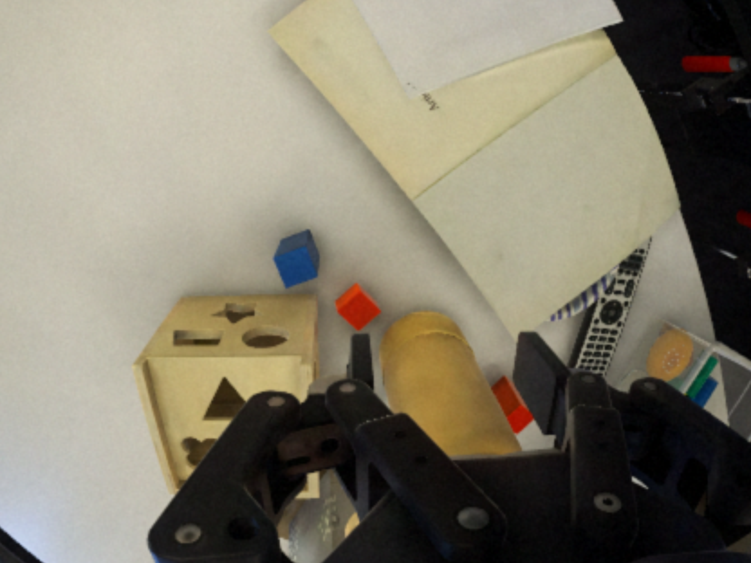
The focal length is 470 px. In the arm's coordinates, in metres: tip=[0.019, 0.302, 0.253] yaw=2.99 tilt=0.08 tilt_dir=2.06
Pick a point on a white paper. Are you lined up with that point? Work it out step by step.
White paper: at (455, 20)
Going straight down, the gripper lands at: (375, 202)
Offset right in the picture ≈ 0.062 m
Offset up in the picture ≈ 0.163 m
Picture right, in the arm's axes = (cos(yaw), sin(yaw)) = (cos(2.99), sin(2.99)) = (-0.989, 0.151)
Picture up, in the arm's axes = (-sin(yaw), cos(yaw)) = (-0.151, -0.989)
Move = offset right × picture right + offset up × picture up = 0.062 × (-0.989, 0.151) + 0.163 × (-0.151, -0.989) = (-0.086, -0.152) m
Target = tip + move = (0.019, 0.302) + (-0.086, -0.152) = (-0.067, 0.150) m
Distance to move = √((-0.086)² + (-0.152)²) = 0.175 m
Lined up (within 0.02 m)? 0.175 ≥ 0.02, so no
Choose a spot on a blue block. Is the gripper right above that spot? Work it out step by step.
Blue block: at (293, 269)
Going straight down, the gripper lands at: (375, 202)
Offset right in the picture ≈ -0.074 m
Offset up in the picture ≈ -0.043 m
Picture right, in the arm's axes = (cos(yaw), sin(yaw)) = (cos(2.99), sin(2.99)) = (-0.989, 0.151)
Picture up, in the arm's axes = (-sin(yaw), cos(yaw)) = (-0.151, -0.989)
Move = offset right × picture right + offset up × picture up = -0.074 × (-0.989, 0.151) + (-0.043) × (-0.151, -0.989) = (0.080, 0.031) m
Target = tip + move = (0.019, 0.302) + (0.080, 0.031) = (0.099, 0.333) m
Distance to move = √(0.080² + 0.031²) = 0.086 m
Lined up (within 0.02 m)? 0.086 ≥ 0.02, so no
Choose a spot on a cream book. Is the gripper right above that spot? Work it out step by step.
Cream book: at (515, 192)
Going straight down, the gripper lands at: (375, 202)
Offset right in the picture ≈ 0.117 m
Offset up in the picture ≈ 0.019 m
Picture right, in the arm's axes = (cos(yaw), sin(yaw)) = (cos(2.99), sin(2.99)) = (-0.989, 0.151)
Picture up, in the arm's axes = (-sin(yaw), cos(yaw)) = (-0.151, -0.989)
Move = offset right × picture right + offset up × picture up = 0.117 × (-0.989, 0.151) + 0.019 × (-0.151, -0.989) = (-0.119, -0.001) m
Target = tip + move = (0.019, 0.302) + (-0.119, -0.001) = (-0.100, 0.301) m
Distance to move = √((-0.119)² + (-0.001)²) = 0.119 m
Lined up (within 0.02 m)? 0.119 ≥ 0.02, so no
